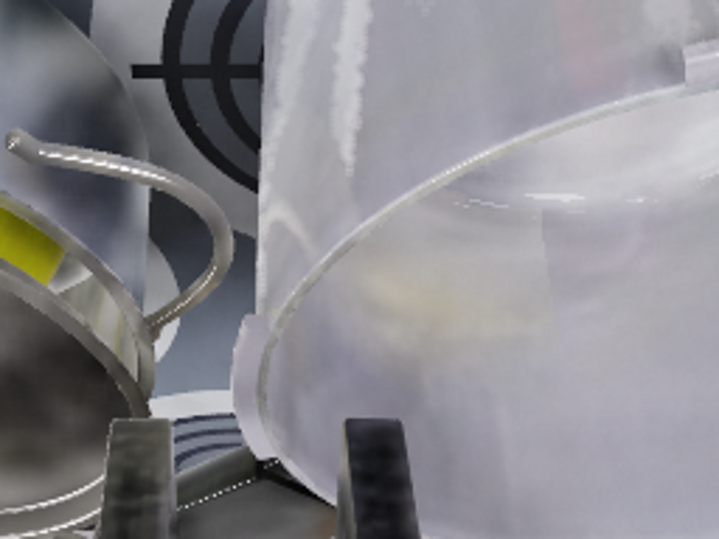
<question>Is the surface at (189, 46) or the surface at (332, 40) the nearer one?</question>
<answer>surface at (332, 40)</answer>
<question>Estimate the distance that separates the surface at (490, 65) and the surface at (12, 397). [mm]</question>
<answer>111</answer>
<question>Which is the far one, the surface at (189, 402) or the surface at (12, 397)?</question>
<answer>surface at (189, 402)</answer>
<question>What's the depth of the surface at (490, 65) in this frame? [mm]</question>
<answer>117</answer>
